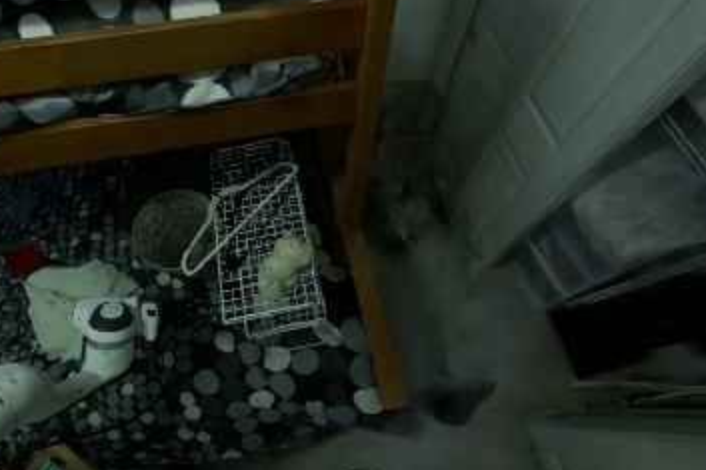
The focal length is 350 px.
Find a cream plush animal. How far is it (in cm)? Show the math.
Location: (273, 287)
Endpoints: (262, 293), (301, 241)
Size in the image = √((301 − 262)² + (293 − 241)²) = 65 px
Actual size ≈ 15.8 cm
Depth = focal length × actual size ÷ size in the image = 350 × 15.8 ÷ 65 = 85.1 cm
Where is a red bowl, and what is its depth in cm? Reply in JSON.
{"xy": [19, 265], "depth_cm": 132.5}
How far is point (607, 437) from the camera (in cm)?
124.4
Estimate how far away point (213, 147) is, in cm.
139.6
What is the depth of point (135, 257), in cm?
133.6
